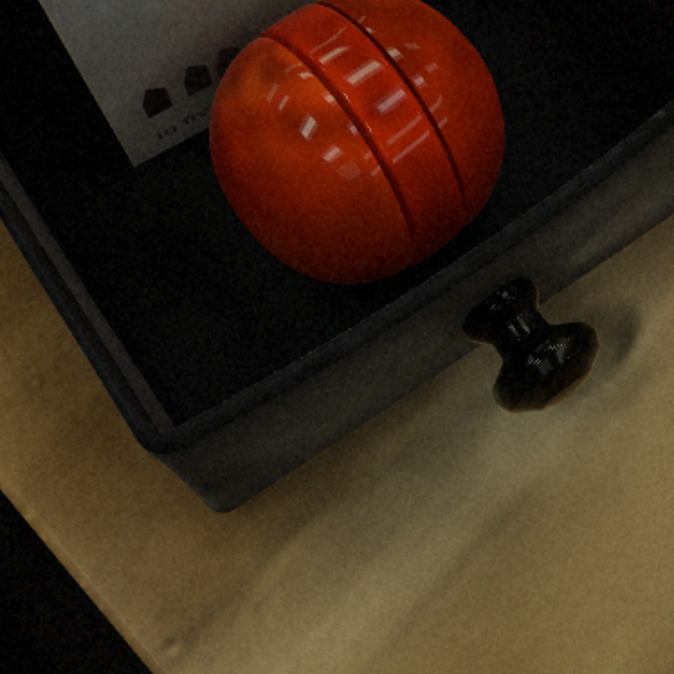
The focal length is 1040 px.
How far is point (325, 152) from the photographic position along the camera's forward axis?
0.184 metres

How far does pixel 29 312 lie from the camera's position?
24.2 centimetres

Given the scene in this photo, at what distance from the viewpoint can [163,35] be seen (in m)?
0.204

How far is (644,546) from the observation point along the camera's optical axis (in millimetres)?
216

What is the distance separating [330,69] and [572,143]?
76mm

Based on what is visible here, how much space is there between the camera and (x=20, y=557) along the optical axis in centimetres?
95.4

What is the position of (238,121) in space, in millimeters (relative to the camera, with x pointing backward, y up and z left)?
(-191, 40, 18)

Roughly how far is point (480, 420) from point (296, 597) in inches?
2.07

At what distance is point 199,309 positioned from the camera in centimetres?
23.2

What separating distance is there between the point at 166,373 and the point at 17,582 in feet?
2.579

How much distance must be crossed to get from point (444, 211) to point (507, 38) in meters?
0.073

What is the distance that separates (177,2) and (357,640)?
0.131 meters

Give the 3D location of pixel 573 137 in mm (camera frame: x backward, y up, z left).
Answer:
(-237, 46, -55)

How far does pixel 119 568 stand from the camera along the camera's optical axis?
22.3 centimetres

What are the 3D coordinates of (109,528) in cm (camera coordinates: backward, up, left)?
(-22.6, -4.0, 4.8)

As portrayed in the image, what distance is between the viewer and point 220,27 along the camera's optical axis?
213 millimetres

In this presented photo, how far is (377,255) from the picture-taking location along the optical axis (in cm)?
19.7
